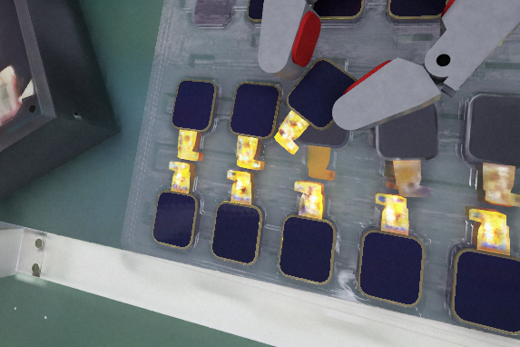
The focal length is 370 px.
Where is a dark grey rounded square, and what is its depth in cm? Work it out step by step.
Position in the image: (498, 152)
Endpoints: (496, 94), (496, 203)
Apparent size = 203 - 94 = 109 px
Real size ≈ 6.2 cm
Distance from the camera = focal length · real size / apparent size = 370 · 6.2 / 109 = 21.0 cm
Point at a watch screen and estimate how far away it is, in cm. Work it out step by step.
Position in the image: (309, 238)
Endpoints: (303, 280), (314, 183)
Apparent size = √((314 - 303)² + (280 - 183)²) = 98 px
Real size ≈ 6.2 cm
Distance from the camera = focal length · real size / apparent size = 370 · 6.2 / 98 = 23.4 cm
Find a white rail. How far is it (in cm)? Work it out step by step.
Position in the image: (280, 326)
Endpoints: (228, 332), (240, 290)
Apparent size = √((240 - 228)² + (332 - 290)²) = 44 px
Real size ≈ 3.0 cm
Distance from the camera = focal length · real size / apparent size = 370 · 3.0 / 44 = 25.2 cm
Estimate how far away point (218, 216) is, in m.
0.262
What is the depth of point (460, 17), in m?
0.171
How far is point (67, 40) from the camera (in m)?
0.309
